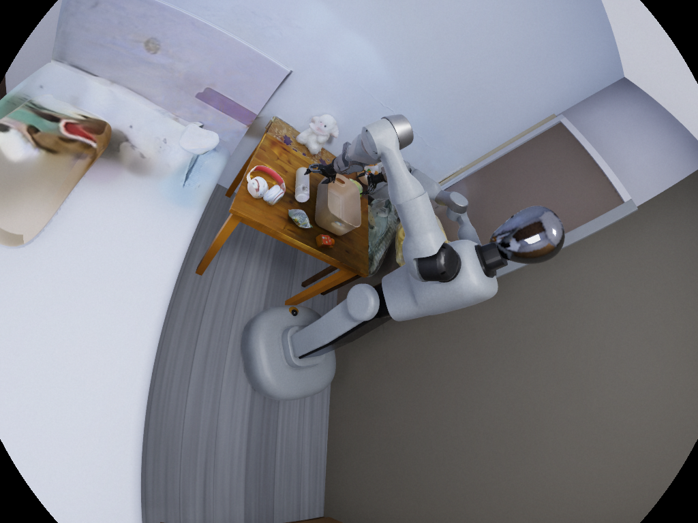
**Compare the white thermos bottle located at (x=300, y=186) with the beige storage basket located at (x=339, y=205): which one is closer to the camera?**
The white thermos bottle.

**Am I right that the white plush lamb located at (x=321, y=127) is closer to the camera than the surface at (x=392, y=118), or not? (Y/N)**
N.

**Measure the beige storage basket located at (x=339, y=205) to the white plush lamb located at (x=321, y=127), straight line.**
0.4 metres.

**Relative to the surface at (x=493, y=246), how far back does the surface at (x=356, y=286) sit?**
0.3 metres.

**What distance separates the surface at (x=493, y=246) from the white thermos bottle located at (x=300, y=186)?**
0.8 metres.

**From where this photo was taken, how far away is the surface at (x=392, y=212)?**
1.8 metres.

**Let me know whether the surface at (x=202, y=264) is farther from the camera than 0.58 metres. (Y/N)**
Y.

